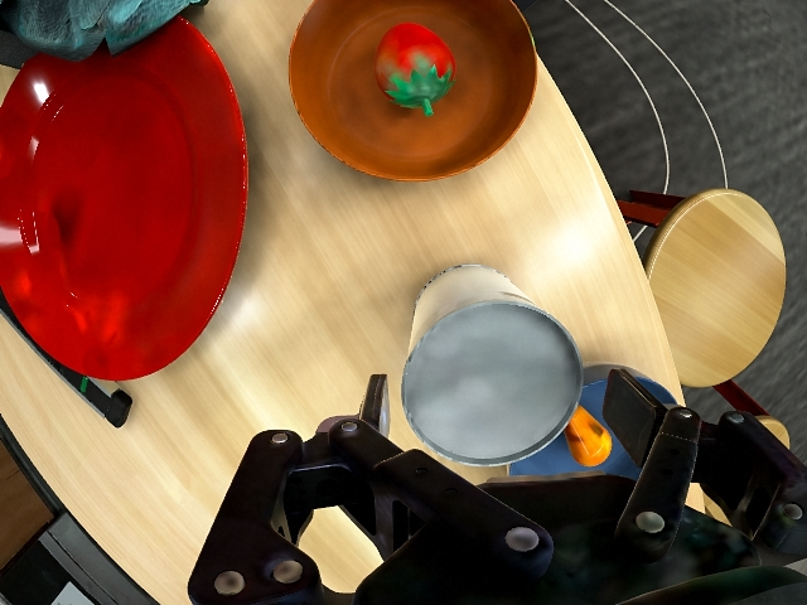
What's the left-right, up-down, front-back correction to get the jaws on the red strawberry? 0.039 m left / 0.141 m up / 0.041 m forward
how much do i slide the jaws over and up or down so they're lined up on the orange toy food 0.071 m right / 0.064 m down
In this image, is the spot at pixel (x=404, y=309) less than 0.06 m from the tips of the fingers? no
To grab the spot at pixel (x=168, y=351), do I steer left or right? left
How far above or below the gripper's pointing line does the spot at pixel (x=156, y=102) sit in the in-hand camera? 0.142 m up
